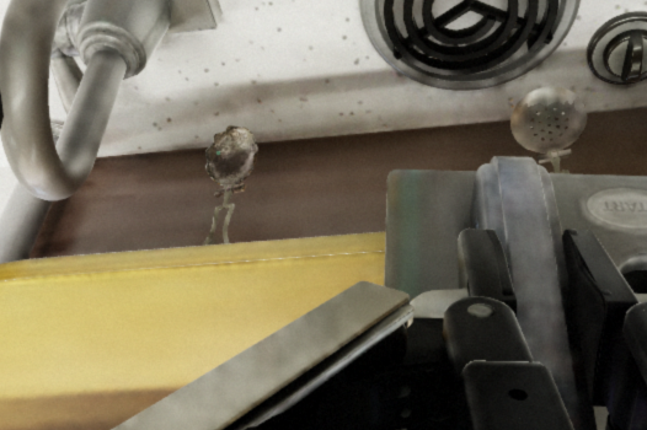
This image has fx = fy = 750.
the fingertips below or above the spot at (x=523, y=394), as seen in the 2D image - Above
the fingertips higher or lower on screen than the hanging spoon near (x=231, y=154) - Lower
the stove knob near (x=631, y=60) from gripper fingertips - 13.4 inches
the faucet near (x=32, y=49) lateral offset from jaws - Left: 6.6 inches
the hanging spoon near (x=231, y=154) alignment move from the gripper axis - Left: 5.2 inches, then down: 2.6 inches
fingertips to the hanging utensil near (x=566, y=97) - 11.5 inches
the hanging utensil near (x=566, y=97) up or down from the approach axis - Down
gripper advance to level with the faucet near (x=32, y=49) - 5.2 inches
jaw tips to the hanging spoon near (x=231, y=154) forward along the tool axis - 11.6 inches
